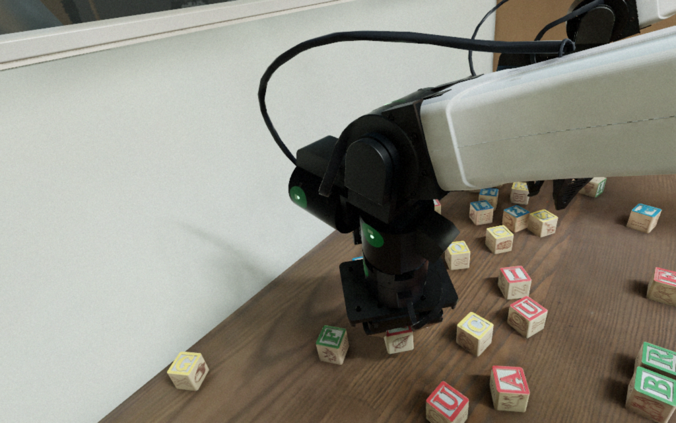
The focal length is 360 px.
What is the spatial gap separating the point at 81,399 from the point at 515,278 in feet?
1.735

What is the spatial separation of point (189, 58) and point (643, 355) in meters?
0.562

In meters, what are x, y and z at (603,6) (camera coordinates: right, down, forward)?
(0.290, -0.223, 0.392)

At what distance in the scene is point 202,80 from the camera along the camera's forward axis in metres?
0.412

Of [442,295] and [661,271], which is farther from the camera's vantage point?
[661,271]

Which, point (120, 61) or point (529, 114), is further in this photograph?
point (120, 61)

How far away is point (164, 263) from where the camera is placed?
42.8 cm

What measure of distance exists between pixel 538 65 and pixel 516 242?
1.540ft

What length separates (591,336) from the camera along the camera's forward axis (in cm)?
41.8

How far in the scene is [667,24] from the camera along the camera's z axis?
0.842 m

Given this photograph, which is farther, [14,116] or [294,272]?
[294,272]

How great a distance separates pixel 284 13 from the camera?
476 mm

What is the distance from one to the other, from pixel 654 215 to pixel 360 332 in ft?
1.570

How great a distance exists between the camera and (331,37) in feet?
0.684

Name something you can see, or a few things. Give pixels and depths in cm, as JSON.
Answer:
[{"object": "letter block", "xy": [651, 388], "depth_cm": 33.0}]

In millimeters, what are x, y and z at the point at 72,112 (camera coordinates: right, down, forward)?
(-239, -89, 325)

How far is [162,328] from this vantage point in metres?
0.445

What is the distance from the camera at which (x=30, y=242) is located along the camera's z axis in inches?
12.72
